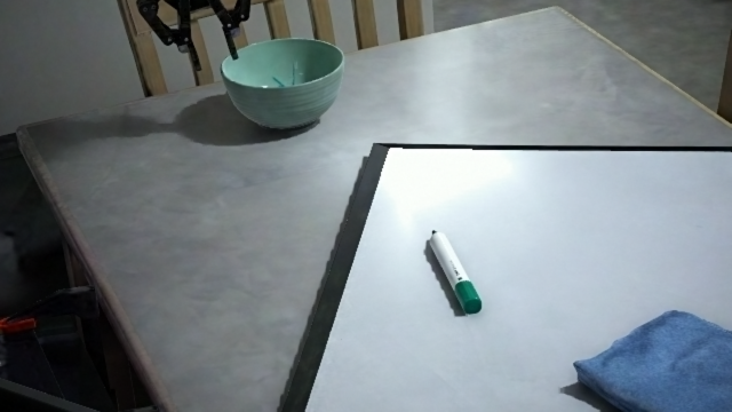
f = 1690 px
Query: Is the green bowl at pixel column 289, row 78 more than 0.058 m in width?
Result: Yep
Query: The white marker at pixel column 446, row 248 and the green bowl at pixel column 289, row 78: which of them is farther from the lens? Answer in a sentence.
Result: It would be the green bowl.
